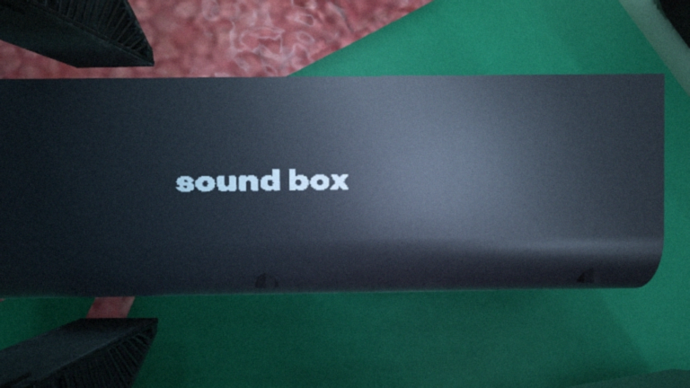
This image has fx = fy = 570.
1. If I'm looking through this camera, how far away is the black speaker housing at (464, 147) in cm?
15.3
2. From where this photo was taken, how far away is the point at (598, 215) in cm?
15.5
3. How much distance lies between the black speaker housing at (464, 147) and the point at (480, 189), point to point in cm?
1.2
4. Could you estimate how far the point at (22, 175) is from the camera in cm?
15.1
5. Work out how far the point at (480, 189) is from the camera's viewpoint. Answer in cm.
15.4
